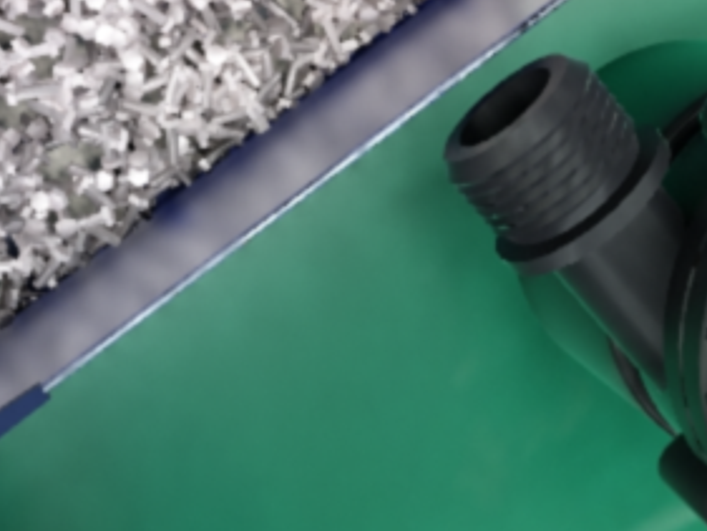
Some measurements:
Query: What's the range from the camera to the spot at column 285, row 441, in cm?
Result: 27.3 centimetres
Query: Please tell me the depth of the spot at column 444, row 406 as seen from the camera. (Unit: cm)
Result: 27.8 centimetres
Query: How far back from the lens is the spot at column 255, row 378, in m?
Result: 0.268 metres
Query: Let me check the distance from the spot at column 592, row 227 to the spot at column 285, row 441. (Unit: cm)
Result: 10.8 centimetres
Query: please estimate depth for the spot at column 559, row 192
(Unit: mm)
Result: 186 millimetres
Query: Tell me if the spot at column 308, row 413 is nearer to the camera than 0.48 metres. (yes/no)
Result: yes
